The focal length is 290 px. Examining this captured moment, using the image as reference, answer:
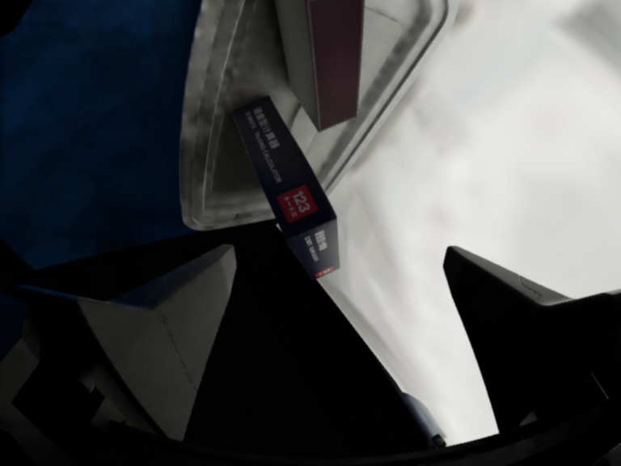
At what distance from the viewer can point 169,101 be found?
20.1 centimetres

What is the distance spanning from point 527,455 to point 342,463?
0.099ft

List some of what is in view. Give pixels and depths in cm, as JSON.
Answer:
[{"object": "small box", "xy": [318, 49], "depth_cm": 14.8}, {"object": "calculator box", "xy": [306, 193], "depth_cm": 20.1}]

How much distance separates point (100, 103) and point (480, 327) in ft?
0.895

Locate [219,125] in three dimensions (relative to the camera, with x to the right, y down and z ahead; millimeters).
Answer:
(-87, -102, 250)

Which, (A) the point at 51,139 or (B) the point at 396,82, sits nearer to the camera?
(A) the point at 51,139

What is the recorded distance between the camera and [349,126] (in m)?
0.335

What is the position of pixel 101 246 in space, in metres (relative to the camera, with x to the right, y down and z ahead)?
(-0.290, 0.019, 0.322)

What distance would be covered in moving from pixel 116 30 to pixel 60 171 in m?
0.148

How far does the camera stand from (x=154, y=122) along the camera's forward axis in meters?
0.212

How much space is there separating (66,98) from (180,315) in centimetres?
20.7

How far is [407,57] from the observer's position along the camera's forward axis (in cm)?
24.1

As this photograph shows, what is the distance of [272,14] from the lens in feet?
0.543

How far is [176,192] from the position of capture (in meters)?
0.310

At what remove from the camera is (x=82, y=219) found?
0.260 metres

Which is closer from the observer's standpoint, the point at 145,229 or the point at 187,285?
the point at 187,285

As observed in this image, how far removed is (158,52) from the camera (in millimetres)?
157
